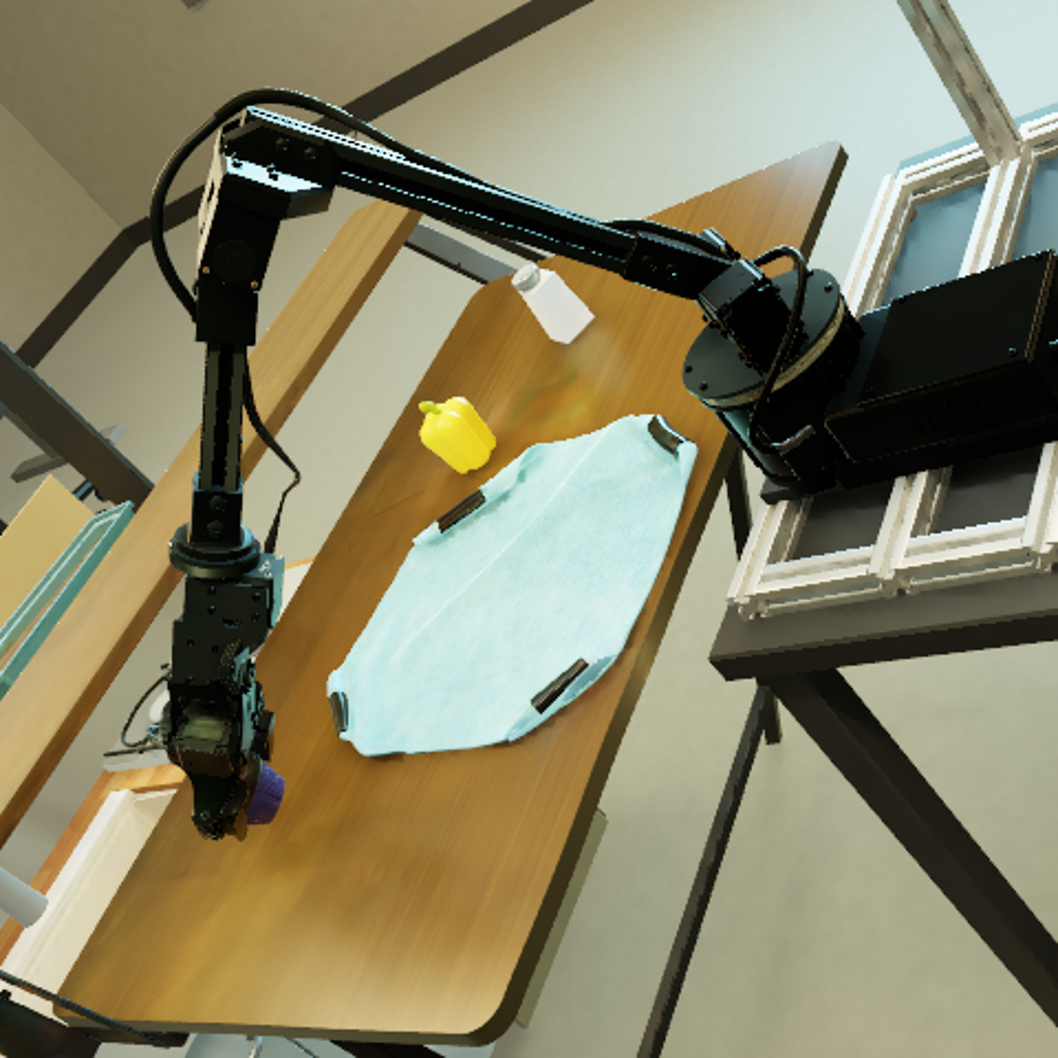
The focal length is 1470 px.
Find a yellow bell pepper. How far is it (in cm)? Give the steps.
Pixel: (441, 428)
Edge pixels: (430, 401), (479, 467)
Size in the image = √((479 − 430)² + (467 − 401)²) = 82 px
Physical size ≈ 6.7 cm
Depth = focal length × physical size ÷ size in the image = 1470 × 6.7 ÷ 82 = 120.1 cm
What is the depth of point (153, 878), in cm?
106.3
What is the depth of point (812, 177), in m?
1.210
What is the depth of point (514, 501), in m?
1.125
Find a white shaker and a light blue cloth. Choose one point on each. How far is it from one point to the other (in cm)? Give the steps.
White shaker: at (545, 298), depth ≈ 125.6 cm
Light blue cloth: at (591, 525), depth ≈ 102.9 cm
Gap across the image ≈ 19.8 cm
Depth gap = 125.6 − 102.9 = 22.7 cm
Total distance = √(gap across the image² + depth gap²) = √(19.8² + 22.7²) = 30.1 cm
